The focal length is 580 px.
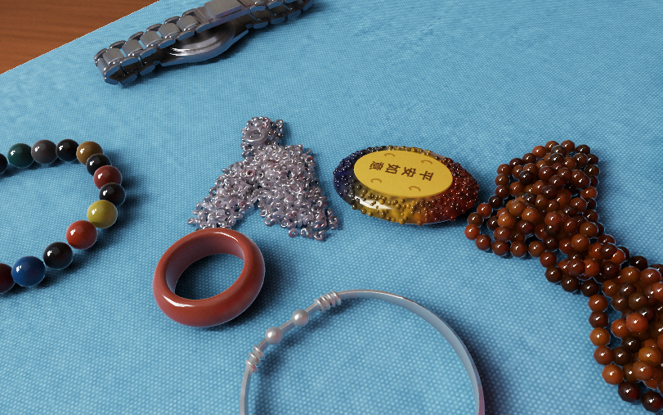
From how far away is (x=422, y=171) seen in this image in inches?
6.33

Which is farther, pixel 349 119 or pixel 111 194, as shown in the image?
pixel 349 119

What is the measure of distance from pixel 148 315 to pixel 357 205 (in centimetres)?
6.2

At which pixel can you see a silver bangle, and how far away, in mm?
(460, 349), 127 mm

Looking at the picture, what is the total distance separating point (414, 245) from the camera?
15.4cm

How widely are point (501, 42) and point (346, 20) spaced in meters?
0.06

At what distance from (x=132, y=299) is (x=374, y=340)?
65 mm

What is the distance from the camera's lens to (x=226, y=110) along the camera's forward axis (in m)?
0.20

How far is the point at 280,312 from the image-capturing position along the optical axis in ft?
0.47

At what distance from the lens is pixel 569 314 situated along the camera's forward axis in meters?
0.14

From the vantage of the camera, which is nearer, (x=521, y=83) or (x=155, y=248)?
(x=155, y=248)

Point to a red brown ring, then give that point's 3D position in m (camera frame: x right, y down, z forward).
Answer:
(229, 305), at (-0.024, 0.023, 0.139)

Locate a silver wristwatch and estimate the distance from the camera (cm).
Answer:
(214, 18), 22.8 cm

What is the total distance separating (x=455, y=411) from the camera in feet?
0.40

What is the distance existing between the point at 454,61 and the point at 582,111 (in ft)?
0.16

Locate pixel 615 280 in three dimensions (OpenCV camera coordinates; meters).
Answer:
(0.066, 0.017, 0.136)

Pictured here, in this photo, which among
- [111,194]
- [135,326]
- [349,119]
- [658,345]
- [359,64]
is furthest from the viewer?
[359,64]

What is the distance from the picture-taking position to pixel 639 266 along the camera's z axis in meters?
0.14

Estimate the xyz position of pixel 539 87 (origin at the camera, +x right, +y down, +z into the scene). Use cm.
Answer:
(6.9, -4.0, 19.4)

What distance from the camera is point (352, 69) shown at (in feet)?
0.70

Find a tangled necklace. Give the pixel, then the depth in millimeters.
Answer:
(295, 194), 164 millimeters
